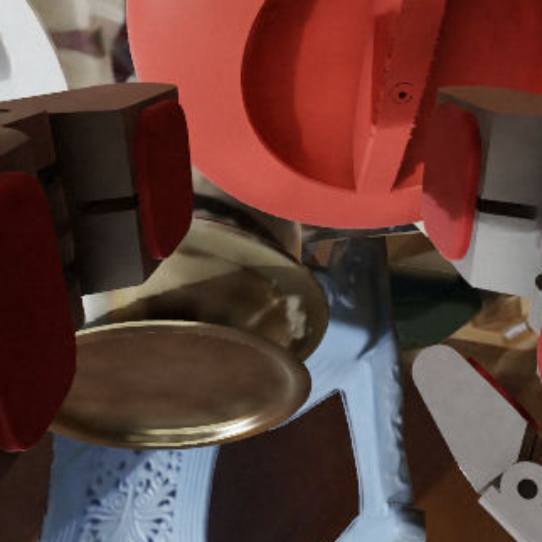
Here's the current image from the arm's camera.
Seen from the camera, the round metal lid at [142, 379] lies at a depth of 296 millimeters.
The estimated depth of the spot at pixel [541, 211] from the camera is 97 millimeters.
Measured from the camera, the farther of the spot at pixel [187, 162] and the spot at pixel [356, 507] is the spot at pixel [356, 507].
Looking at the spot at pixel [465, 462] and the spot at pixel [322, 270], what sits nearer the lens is the spot at pixel [465, 462].
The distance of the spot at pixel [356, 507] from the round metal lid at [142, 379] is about 1016 millimeters.
